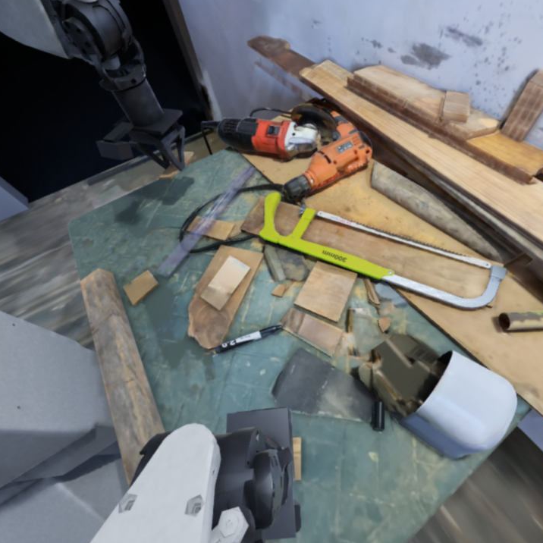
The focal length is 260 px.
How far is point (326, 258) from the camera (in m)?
0.475
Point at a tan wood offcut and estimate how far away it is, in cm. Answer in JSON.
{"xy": [329, 293], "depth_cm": 45.3}
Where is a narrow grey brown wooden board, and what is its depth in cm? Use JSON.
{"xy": [131, 415], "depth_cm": 36.7}
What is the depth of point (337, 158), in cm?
55.5
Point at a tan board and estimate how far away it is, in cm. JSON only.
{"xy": [476, 124], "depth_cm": 47.9}
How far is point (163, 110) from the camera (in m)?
0.472
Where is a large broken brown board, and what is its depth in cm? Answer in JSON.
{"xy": [215, 330], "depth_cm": 43.9}
